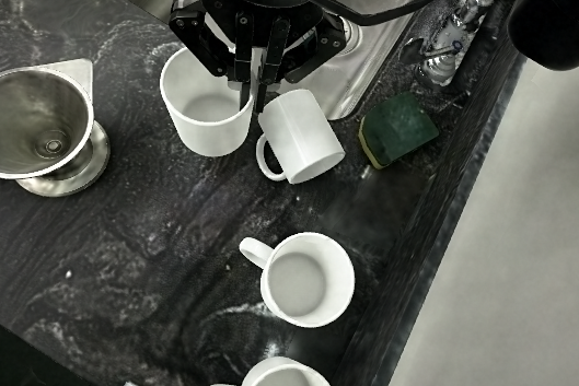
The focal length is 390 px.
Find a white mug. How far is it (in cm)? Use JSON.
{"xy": [293, 293], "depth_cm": 41.3}
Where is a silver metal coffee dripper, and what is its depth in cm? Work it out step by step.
Position in the image: (27, 123)
Edges: (17, 68), (42, 195)
Apparent span = √((42 - 17)² + (195 - 68)²) = 129 px
Actual span ≈ 12.6 cm
Depth = focal length · actual span / apparent span = 390 · 12.6 / 129 = 38.1 cm
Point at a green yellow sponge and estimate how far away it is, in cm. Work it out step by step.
Position in the image: (403, 136)
Edges: (362, 146), (425, 111)
Apparent span = √((425 - 362)² + (146 - 111)²) = 72 px
Actual span ≈ 9.5 cm
Depth = focal length · actual span / apparent span = 390 · 9.5 / 72 = 51.5 cm
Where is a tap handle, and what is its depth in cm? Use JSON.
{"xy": [409, 56], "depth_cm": 45.2}
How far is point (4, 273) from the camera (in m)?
0.376
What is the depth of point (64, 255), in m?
0.391
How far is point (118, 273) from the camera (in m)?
0.394
